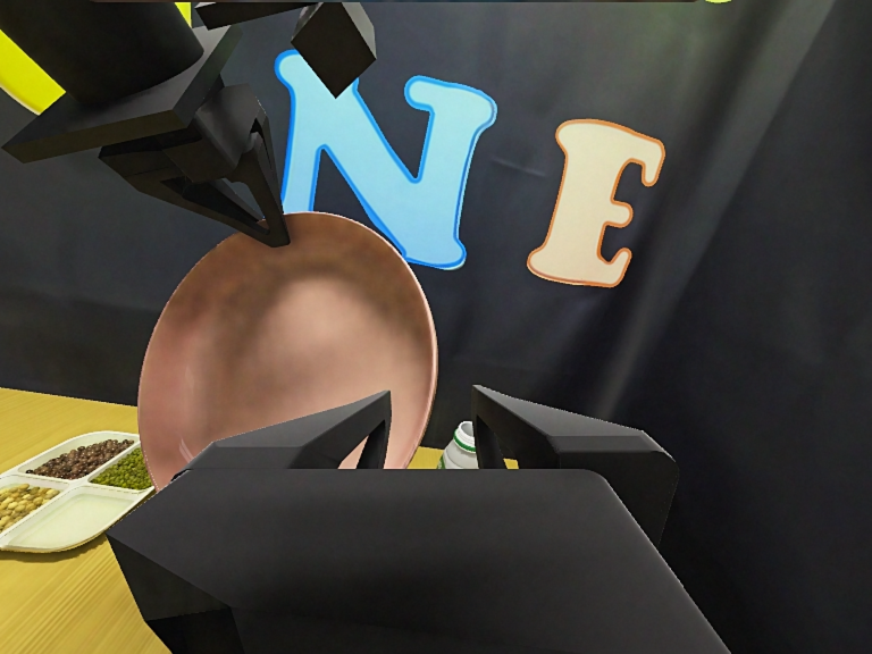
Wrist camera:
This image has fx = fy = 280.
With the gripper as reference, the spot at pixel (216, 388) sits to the left.
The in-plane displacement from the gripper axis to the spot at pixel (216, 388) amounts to 163 mm to the left and 37 mm down.
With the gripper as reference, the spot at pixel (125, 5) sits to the left.
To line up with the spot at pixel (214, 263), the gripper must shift left.
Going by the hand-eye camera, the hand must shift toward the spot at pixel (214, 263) up.
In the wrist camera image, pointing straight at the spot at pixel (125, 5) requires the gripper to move up.
